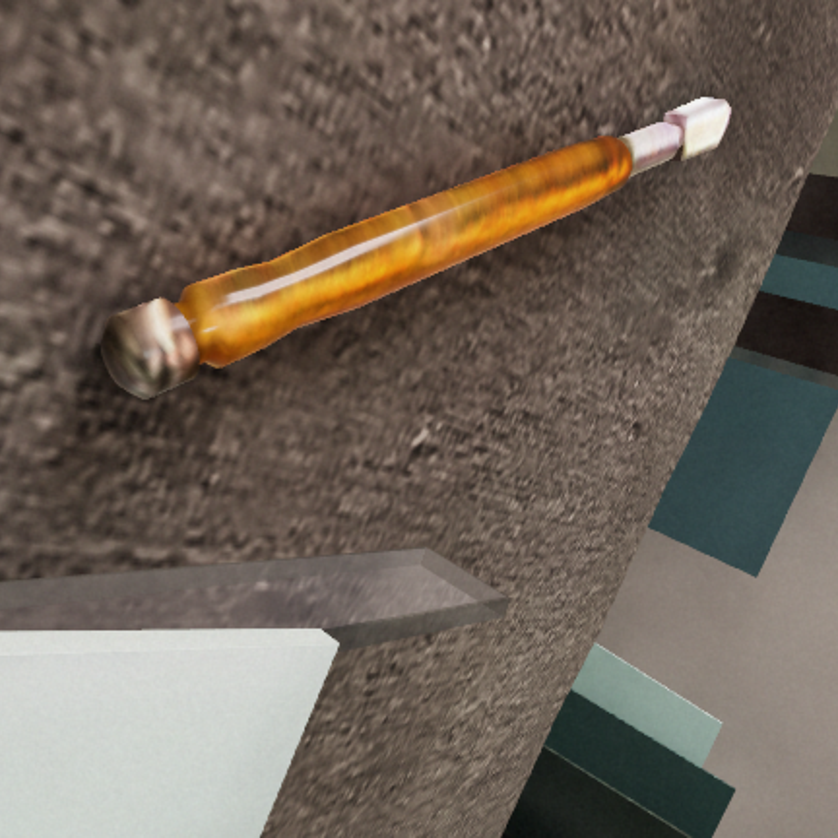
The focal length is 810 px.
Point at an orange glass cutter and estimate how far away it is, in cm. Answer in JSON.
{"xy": [365, 249], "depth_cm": 13.8}
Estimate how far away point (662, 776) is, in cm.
92.7
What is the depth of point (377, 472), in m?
0.183
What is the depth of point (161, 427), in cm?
13.8
